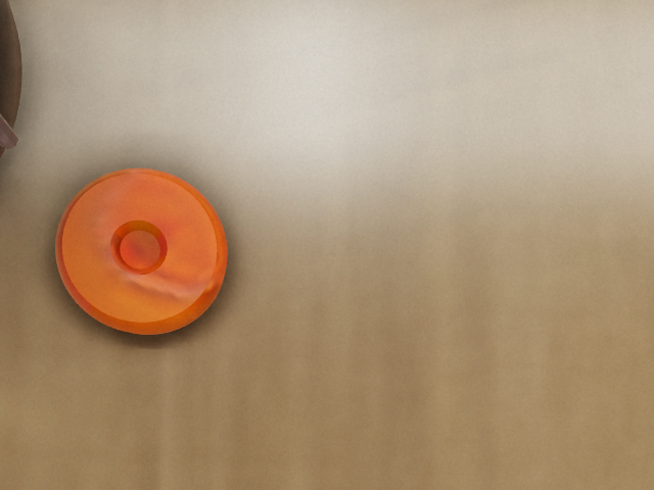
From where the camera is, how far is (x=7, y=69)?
205mm

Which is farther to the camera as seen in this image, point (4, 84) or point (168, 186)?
point (168, 186)

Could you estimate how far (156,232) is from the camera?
8.83 inches

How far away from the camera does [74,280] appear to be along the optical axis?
0.220m

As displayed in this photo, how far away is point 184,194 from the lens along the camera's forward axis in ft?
0.736

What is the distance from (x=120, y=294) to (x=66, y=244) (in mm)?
17

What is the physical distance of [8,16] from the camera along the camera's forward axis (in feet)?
0.677

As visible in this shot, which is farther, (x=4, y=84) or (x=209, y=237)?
(x=209, y=237)

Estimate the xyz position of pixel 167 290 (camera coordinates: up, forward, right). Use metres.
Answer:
(-0.010, 0.221, -0.036)

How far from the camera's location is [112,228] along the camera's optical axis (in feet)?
0.730

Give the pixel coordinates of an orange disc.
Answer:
(150,277)

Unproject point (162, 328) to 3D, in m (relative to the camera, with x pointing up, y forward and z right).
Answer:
(-0.019, 0.223, -0.037)

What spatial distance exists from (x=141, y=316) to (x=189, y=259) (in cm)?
1.7

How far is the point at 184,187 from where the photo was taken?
22.5cm

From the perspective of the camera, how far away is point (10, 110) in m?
0.216

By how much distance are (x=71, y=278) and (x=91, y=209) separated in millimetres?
16

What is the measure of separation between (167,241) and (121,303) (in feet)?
0.057

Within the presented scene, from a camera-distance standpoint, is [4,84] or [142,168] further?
[142,168]
